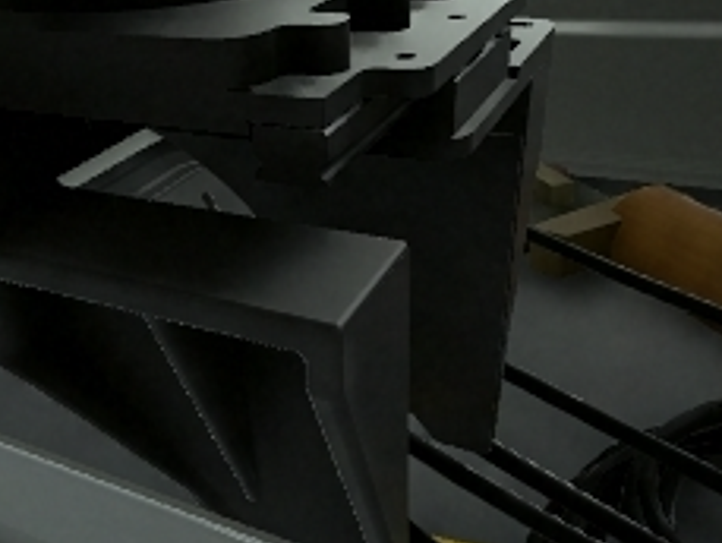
### Compare the depth of the point at (695, 342) and the point at (80, 352); which is closer to the camera? Format: JSON
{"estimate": "point at (80, 352)"}

### How far from the camera would you say the point at (398, 535) is (inches)? Format: JSON
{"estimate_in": 4.6}

### I'd like the distance from the camera to the point at (490, 200). [inches] Format: JSON
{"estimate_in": 6.1}

### Check: the point at (228, 295) nearer than 1.4 inches to camera? Format: JSON
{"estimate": false}

### Compared with the point at (238, 377), is the point at (310, 352) closer to the camera? Format: JSON
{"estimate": true}

### Judging from the image, how far is the point at (695, 342) from the point at (398, 535) (inches)? Format: JSON
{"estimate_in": 8.1}

### In three-dimensional space, how far apart are the point at (238, 377) and the point at (310, 352) (inches)? Format: JSON
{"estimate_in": 1.3}

